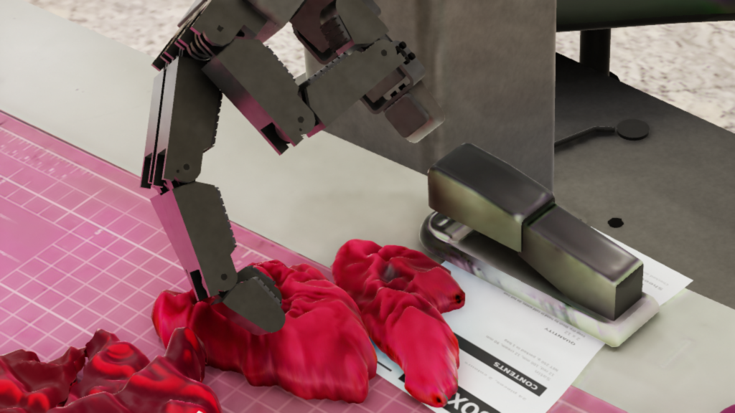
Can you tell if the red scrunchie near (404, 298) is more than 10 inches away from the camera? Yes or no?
Yes
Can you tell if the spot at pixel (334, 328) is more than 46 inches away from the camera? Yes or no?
No
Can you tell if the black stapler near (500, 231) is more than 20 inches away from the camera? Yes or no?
Yes
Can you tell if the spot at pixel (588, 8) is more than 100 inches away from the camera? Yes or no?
No
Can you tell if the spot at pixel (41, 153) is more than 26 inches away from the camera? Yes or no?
Yes
